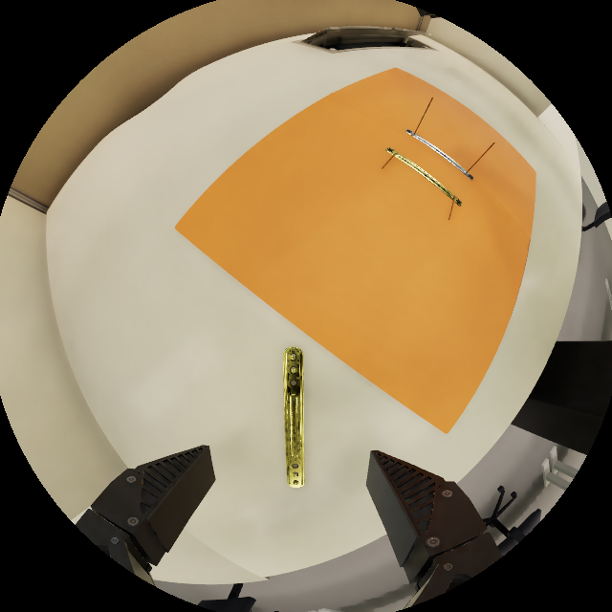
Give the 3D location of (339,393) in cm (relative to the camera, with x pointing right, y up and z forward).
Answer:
(2.8, -7.1, 16.8)

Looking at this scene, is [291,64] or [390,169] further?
[291,64]

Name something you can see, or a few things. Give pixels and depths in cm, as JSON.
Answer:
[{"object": "gold metal bar", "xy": [296, 402], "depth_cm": 16.5}, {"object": "orange sheet", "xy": [410, 227], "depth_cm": 18.0}]

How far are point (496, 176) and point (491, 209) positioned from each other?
0.080 meters

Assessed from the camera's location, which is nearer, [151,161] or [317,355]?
[317,355]

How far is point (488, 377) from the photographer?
165 mm

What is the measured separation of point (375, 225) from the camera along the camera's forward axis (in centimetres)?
18.0

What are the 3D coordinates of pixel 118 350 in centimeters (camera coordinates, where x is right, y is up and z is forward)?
(-20.4, -4.8, 17.4)

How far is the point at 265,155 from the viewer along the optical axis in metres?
0.190

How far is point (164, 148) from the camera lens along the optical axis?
20.0 cm

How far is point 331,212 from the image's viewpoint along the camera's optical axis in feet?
0.596

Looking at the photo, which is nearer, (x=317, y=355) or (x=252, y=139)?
(x=317, y=355)

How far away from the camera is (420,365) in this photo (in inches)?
6.58

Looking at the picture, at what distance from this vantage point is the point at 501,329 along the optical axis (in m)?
0.168

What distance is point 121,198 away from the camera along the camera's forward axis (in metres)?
0.193

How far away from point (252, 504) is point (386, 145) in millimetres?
413

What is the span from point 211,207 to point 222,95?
0.236m
